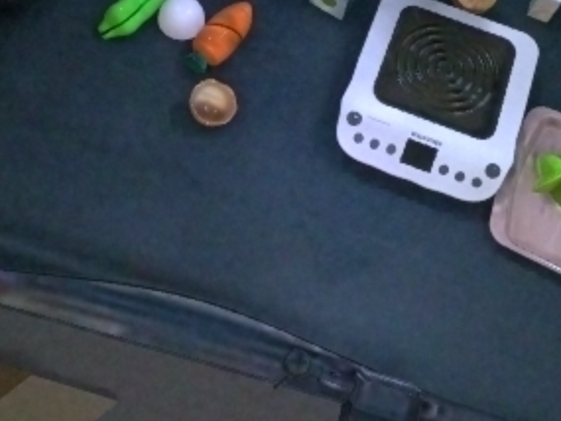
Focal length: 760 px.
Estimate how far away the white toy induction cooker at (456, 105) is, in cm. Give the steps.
Physical size ≈ 15.2 cm
Edge pixels: (356, 68), (519, 128)
Size in pixels = √((519 - 356)² + (128 - 68)²) = 174 px
Distance from the camera = focal length · physical size / size in pixels = 760 · 15.2 / 174 = 66.4 cm
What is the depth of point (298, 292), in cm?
61.2
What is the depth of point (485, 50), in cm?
69.5
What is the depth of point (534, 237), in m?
0.652
